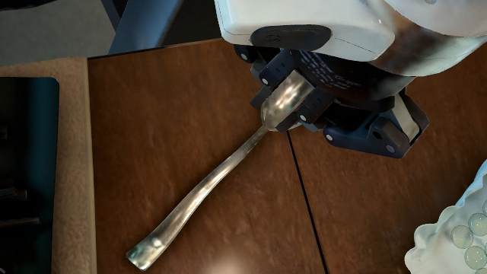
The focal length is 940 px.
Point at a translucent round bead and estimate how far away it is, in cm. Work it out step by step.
Location: (462, 237)
Edges: (453, 228), (470, 245)
Span in pixels = √((470 − 453)² + (245 − 228)²) = 24 px
Actual span ≈ 1.8 cm
Depth = focal length × actual span / span in pixels = 940 × 1.8 / 24 = 70.5 cm
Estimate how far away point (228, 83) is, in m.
0.70
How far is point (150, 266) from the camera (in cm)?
64.2
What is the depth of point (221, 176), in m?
0.66
